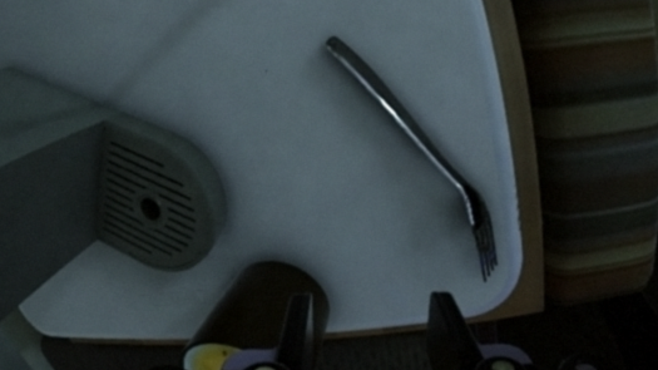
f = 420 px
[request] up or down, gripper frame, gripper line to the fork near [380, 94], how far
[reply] up 6.9 cm
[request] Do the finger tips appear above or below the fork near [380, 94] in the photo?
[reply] below
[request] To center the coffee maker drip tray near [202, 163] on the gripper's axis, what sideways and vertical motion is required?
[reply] left 10.5 cm and up 2.4 cm
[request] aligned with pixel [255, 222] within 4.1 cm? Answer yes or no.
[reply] no
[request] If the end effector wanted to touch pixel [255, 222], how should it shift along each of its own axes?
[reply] left 7.3 cm, down 2.4 cm and forward 18.0 cm
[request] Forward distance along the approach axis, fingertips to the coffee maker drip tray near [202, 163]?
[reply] 16.2 cm
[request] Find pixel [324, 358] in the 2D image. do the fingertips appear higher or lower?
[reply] higher
